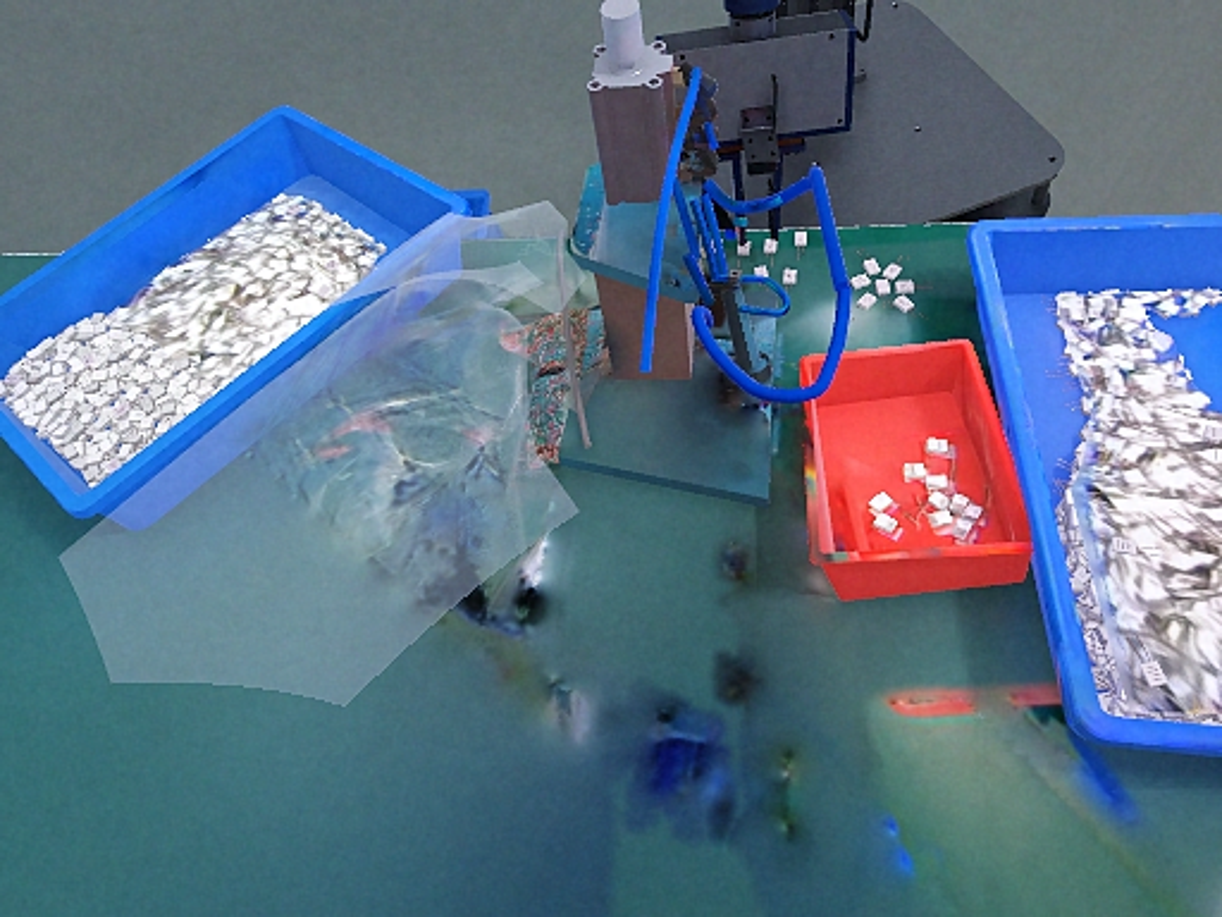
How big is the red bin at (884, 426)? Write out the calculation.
Real size ~ 19.4 cm
Edges: (899, 346), (925, 591)
Apparent size = sqrt((925 - 899)**2 + (591 - 346)**2) = 246 px
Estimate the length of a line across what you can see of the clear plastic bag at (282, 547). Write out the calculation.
Real size ~ 38.8 cm
Edges: (121, 682), (527, 345)
Apparent size = sqrt((527 - 121)**2 + (682 - 345)**2) = 528 px
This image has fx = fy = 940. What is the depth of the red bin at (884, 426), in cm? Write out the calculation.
Distance = focal length * real size / apparent size = 940 * 19.4 / 246 = 74.1 cm
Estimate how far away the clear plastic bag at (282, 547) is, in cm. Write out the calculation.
Distance = focal length * real size / apparent size = 940 * 38.8 / 528 = 69.1 cm
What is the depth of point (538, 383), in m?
0.824
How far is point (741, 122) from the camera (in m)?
0.769
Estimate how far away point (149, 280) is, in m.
0.978
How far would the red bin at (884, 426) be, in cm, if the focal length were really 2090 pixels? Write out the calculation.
Distance = focal length * real size / apparent size = 2090 * 19.4 / 246 = 164.8 cm
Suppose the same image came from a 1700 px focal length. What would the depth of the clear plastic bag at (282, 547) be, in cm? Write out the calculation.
Distance = focal length * real size / apparent size = 1700 * 38.8 / 528 = 124.9 cm
